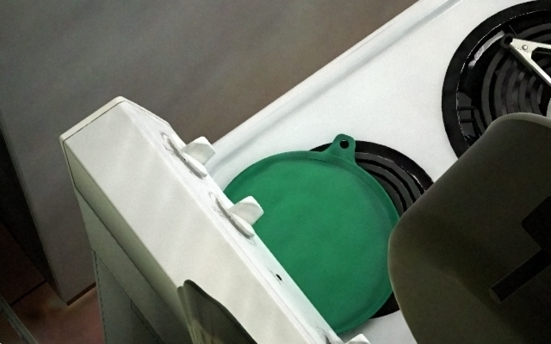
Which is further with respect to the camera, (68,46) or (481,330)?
(68,46)

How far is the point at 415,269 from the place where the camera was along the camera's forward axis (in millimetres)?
816

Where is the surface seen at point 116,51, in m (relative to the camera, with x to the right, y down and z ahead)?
(-0.182, -0.139, 1.988)

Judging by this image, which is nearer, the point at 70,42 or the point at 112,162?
the point at 112,162

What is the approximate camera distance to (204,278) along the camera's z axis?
1.46 meters

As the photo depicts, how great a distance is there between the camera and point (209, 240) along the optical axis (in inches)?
57.87

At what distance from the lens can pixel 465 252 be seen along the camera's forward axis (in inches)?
30.00

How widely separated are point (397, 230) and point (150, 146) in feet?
2.29

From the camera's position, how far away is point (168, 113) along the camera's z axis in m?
2.25

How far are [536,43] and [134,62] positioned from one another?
0.51m

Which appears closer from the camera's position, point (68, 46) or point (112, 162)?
point (112, 162)

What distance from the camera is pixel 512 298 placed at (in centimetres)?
74.2

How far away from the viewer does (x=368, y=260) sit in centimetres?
170.4

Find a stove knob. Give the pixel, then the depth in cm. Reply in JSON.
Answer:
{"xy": [201, 150], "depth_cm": 155.6}

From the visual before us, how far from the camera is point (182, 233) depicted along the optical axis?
147.2 cm

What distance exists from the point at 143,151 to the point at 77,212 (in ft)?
2.74

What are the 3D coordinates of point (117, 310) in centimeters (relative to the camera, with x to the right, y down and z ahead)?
(-16.8, 14.7, 184.3)

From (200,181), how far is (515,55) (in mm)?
418
